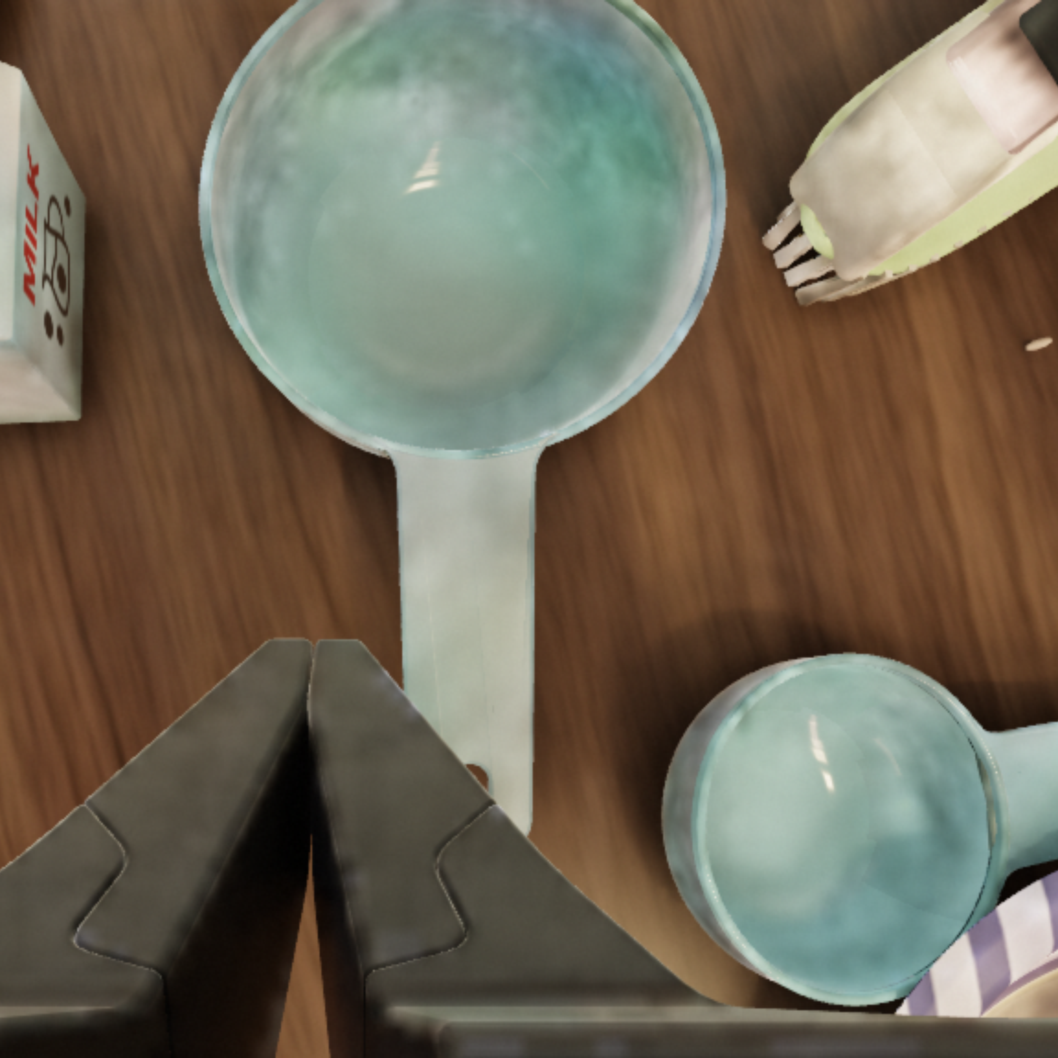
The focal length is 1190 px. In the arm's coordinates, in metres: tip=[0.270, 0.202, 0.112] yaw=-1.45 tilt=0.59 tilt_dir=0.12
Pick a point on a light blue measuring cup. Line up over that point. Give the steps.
Light blue measuring cup: at (553, 270)
Spot straight below the gripper: (346, 712)
Gap right in the image ≈ 0.043 m
Gap up in the image ≈ 0.092 m
Image right, in the arm's axes = (cos(yaw), sin(yaw)) = (cos(-1.45), sin(-1.45)) = (0.121, -0.993)
Image up, in the arm's axes = (-sin(yaw), cos(yaw)) = (0.993, 0.121)
Move = gap right × image right + gap up × image up = 0.043 × (0.121, -0.993) + 0.092 × (0.993, 0.121) = (0.097, -0.032) m
Goal = tip + move = (0.270, 0.202) + (0.097, -0.032) = (0.367, 0.170) m
Distance to move = √(0.097² + (-0.032)²) = 0.102 m
Already lined up (within 0.02 m)? 0.102 ≥ 0.02, so no
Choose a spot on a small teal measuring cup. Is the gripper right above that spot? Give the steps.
Small teal measuring cup: at (860, 884)
Spot straight below the gripper: (346, 712)
Gap right in the image ≈ 0.101 m
Gap up in the image ≈ -0.034 m
Image right, in the arm's axes = (cos(yaw), sin(yaw)) = (cos(-1.45), sin(-1.45)) = (0.121, -0.993)
Image up, in the arm's axes = (-sin(yaw), cos(yaw)) = (0.993, 0.121)
Move = gap right × image right + gap up × image up = 0.101 × (0.121, -0.993) + (-0.034) × (0.993, 0.121) = (-0.022, -0.104) m
Goal = tip + move = (0.270, 0.202) + (-0.022, -0.104) = (0.248, 0.098) m
Distance to move = √((-0.022)² + (-0.104)²) = 0.106 m
Lined up (within 0.02 m)? 0.106 ≥ 0.02, so no
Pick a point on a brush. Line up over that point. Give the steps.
Brush: at (1047, 105)
Spot straight below the gripper: (346, 712)
Gap right in the image ≈ 0.119 m
Gap up in the image ≈ 0.099 m
Image right, in the arm's axes = (cos(yaw), sin(yaw)) = (cos(-1.45), sin(-1.45)) = (0.121, -0.993)
Image up, in the arm's axes = (-sin(yaw), cos(yaw)) = (0.993, 0.121)
Move = gap right × image right + gap up × image up = 0.119 × (0.121, -0.993) + 0.099 × (0.993, 0.121) = (0.113, -0.106) m
Goal = tip + move = (0.270, 0.202) + (0.113, -0.106) = (0.383, 0.096) m
Distance to move = √(0.113² + (-0.106)²) = 0.155 m
Already lined up (within 0.02 m)? 0.155 ≥ 0.02, so no
